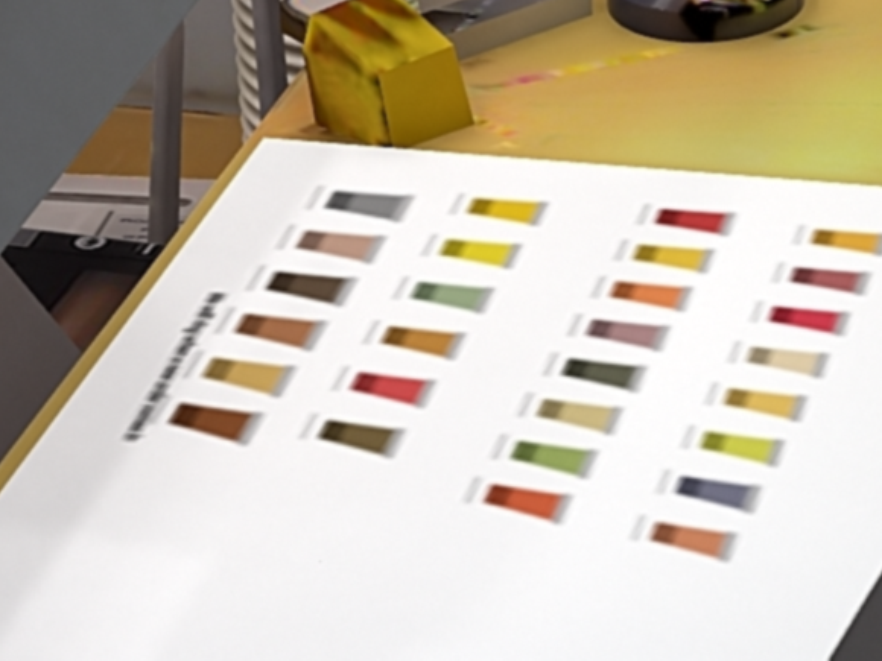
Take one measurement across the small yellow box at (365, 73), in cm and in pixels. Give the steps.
Real size ~ 5.3 cm
Endpoints: (308, 89), (454, 50)
Size in the image = sqrt((454 - 308)**2 + (89 - 50)**2) = 151 px
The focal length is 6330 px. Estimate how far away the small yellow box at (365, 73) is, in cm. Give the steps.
Depth = focal length * real size / size in the image = 6330 * 5.3 / 151 = 222.2 cm
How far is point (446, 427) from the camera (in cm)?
200.2
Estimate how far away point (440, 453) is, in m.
1.986
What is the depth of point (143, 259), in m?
2.347
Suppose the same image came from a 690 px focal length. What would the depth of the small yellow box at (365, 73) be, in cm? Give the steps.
Depth = focal length * real size / size in the image = 690 * 5.3 / 151 = 24.2 cm
